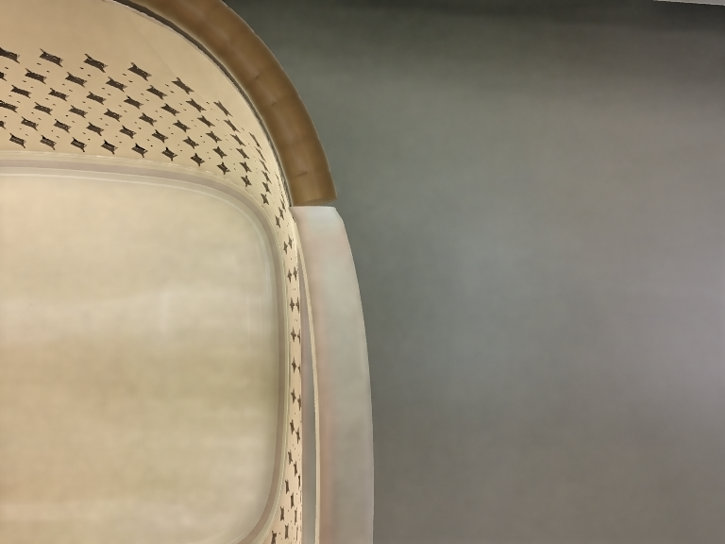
What distance is point (189, 526) from the camera at? Reply in plain English. 28.1 cm or so.
how far point (74, 184) from point (409, 280)
Reply in plain English. The distance is about 15.2 cm.
Tell me the distance from the viewpoint to point (409, 280). Reply in plain English. I'd estimate 29.0 cm.
If I'm looking through this camera, how far away is point (576, 319)? Reply in plain English. The camera is 29.1 cm from point (576, 319).
Tell me the distance between the camera and point (346, 176). Reply in plain English. Somewhere near 28.9 cm.
